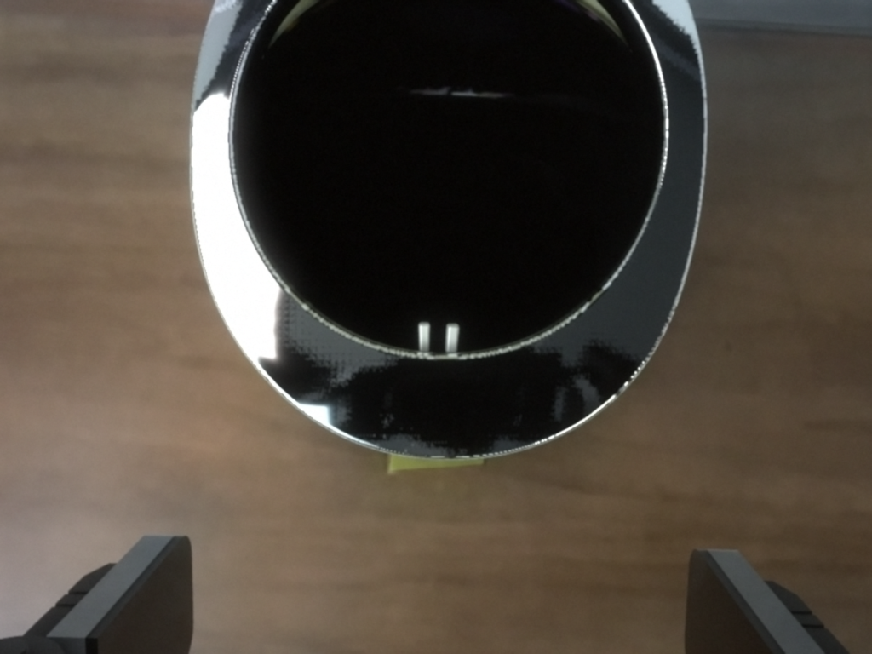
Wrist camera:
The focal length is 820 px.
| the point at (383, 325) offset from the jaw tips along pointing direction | 19.0 cm |
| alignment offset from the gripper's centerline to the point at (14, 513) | 17.4 cm left, 5.4 cm down |
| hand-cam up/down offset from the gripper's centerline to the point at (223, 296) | 4.6 cm up |
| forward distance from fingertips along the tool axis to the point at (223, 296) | 5.3 cm |
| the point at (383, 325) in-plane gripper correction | 2.6 cm left, 2.0 cm up |
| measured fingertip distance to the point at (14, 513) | 25.2 cm |
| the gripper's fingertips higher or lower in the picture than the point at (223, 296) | lower |
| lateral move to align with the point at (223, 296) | 5.2 cm left |
